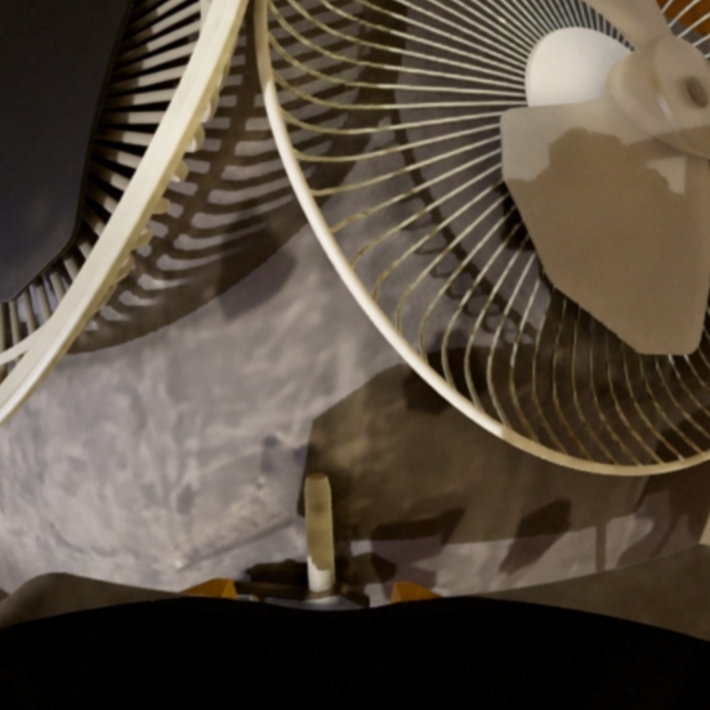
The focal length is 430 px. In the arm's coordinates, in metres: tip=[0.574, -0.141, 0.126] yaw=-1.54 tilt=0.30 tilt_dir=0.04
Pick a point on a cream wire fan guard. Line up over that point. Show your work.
Cream wire fan guard: pixel (588, 56)
Going straight down, the gripper lands at: (315, 526)
Gap right in the picture ~ 0.101 m
Gap up in the picture ~ 0.171 m
Picture right, in the arm's axes = (cos(yaw), sin(yaw)) = (cos(-1.54), sin(-1.54)) = (0.031, -1.000)
Picture up, in the arm's axes = (-sin(yaw), cos(yaw)) = (1.000, 0.031)
Move = gap right * picture right + gap up * picture up = 0.101 * (0.031, -1.000) + 0.171 * (1.000, 0.031) = (0.174, -0.096) m
Goal = tip + move = (0.574, -0.141) + (0.174, -0.096) = (0.748, -0.237) m
Distance to move = sqrt(0.174**2 + (-0.096)**2) = 0.199 m
Already lined up (within 0.02 m)? 0.199 >= 0.02, so no
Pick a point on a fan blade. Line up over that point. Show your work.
Fan blade: pixel (621, 159)
Going straight down, the gripper lands at: (315, 526)
Gap right in the picture ~ 0.098 m
Gap up in the picture ~ 0.124 m
Picture right, in the arm's axes = (cos(yaw), sin(yaw)) = (cos(-1.54), sin(-1.54)) = (0.031, -1.000)
Picture up, in the arm's axes = (-sin(yaw), cos(yaw)) = (1.000, 0.031)
Move = gap right * picture right + gap up * picture up = 0.098 * (0.031, -1.000) + 0.124 * (1.000, 0.031) = (0.127, -0.094) m
Goal = tip + move = (0.574, -0.141) + (0.127, -0.094) = (0.701, -0.235) m
Distance to move = sqrt(0.127**2 + (-0.094)**2) = 0.158 m
Already lined up (within 0.02 m)? 0.158 >= 0.02, so no
